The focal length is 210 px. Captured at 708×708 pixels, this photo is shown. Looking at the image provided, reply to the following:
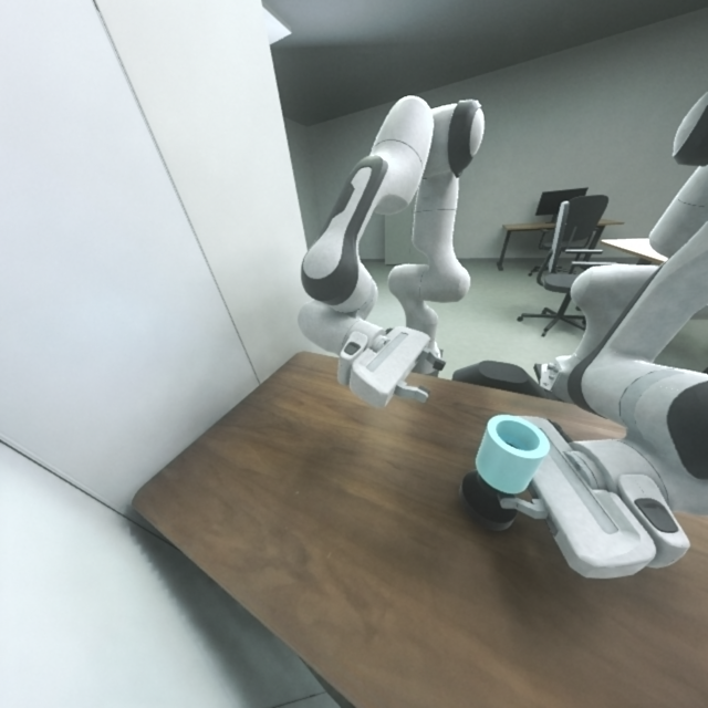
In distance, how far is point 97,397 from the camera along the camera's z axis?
38.0 centimetres

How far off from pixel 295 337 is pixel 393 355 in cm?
56.0

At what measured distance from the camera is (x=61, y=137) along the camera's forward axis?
30.4 centimetres

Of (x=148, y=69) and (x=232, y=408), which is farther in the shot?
(x=232, y=408)

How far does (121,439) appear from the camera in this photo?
418 millimetres

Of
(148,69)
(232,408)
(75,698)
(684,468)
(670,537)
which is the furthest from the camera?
(232,408)

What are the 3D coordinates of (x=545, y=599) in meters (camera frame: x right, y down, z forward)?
(0.253, 0.323, 0.282)

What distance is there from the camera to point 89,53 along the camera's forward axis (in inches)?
12.29

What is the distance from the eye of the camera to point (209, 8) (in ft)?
1.407

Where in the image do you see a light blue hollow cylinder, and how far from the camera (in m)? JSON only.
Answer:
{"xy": [507, 459], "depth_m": 0.257}

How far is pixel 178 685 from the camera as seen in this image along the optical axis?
0.228m

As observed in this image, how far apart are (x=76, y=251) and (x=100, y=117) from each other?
8.24 inches

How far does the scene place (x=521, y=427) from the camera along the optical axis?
284 millimetres

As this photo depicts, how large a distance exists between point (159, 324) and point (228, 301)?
162 mm

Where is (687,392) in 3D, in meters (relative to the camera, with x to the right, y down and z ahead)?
(0.364, 0.042, 0.234)

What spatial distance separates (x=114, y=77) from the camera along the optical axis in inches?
13.25

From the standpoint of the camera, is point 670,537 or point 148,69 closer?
point 670,537

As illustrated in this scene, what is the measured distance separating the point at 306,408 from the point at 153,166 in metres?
0.587
